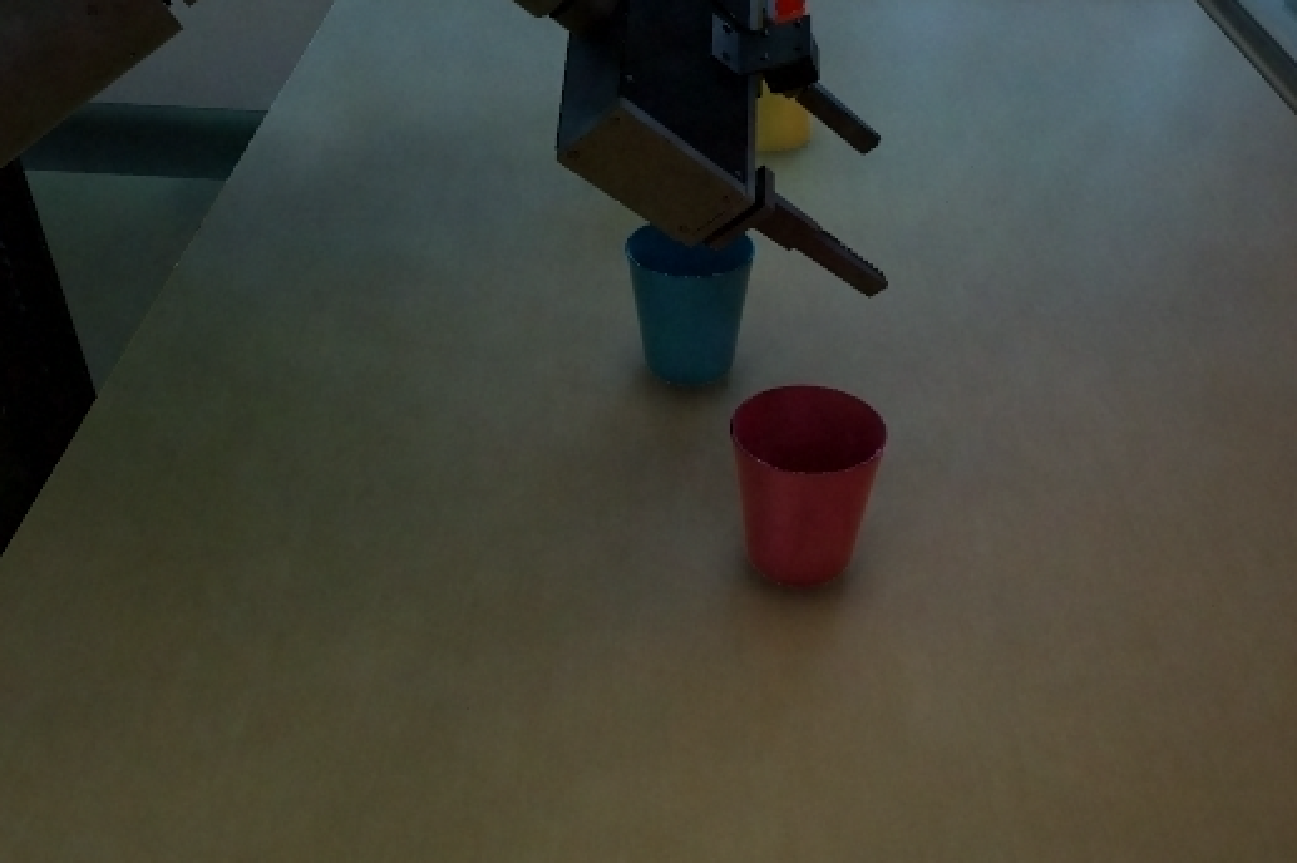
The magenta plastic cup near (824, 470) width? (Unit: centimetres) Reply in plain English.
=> I'd say 6.7 cm.
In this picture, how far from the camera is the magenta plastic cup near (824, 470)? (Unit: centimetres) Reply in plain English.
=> About 70.8 cm from the camera.
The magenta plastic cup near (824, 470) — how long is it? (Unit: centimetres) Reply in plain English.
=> around 10.0 cm
